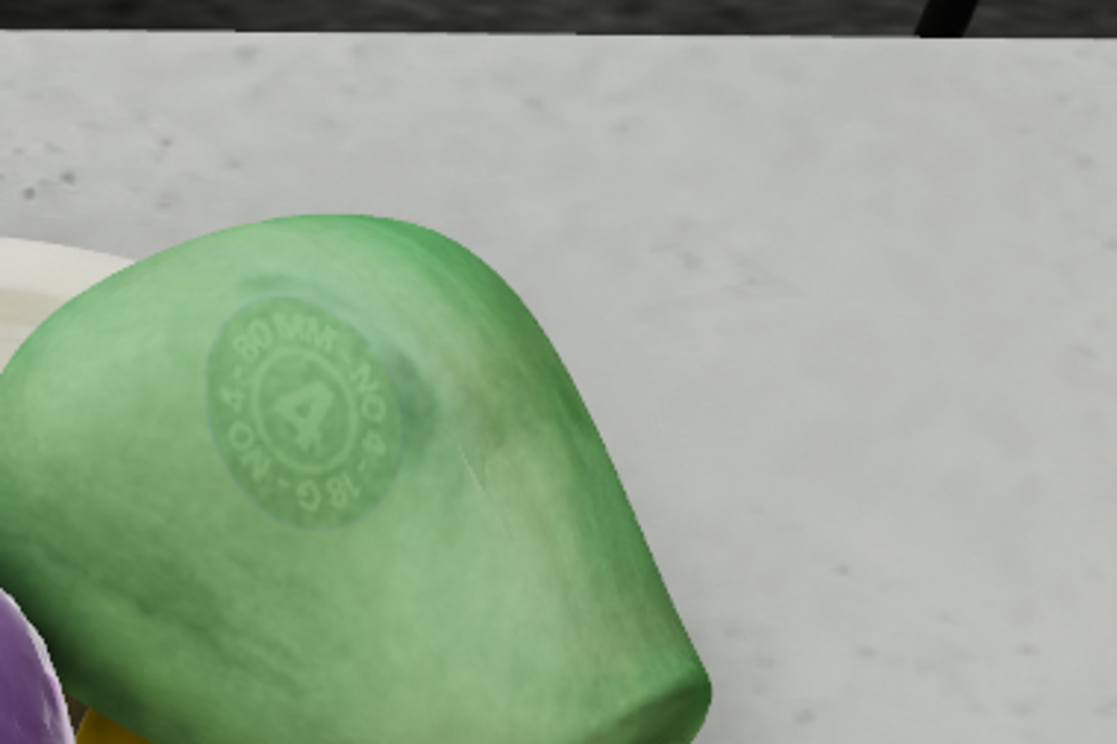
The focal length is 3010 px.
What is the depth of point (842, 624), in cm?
36.9
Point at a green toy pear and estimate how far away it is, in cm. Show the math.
Location: (468, 616)
Endpoints: (21, 345), (710, 702)
Apparent size = sqrt((710 - 21)^2 + (702 - 345)^2) = 776 px
Real size ≈ 8.0 cm
Distance from the camera = focal length * real size / apparent size = 3010 * 8.0 / 776 = 31.0 cm
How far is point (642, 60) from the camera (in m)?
0.43
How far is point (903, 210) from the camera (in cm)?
41.5
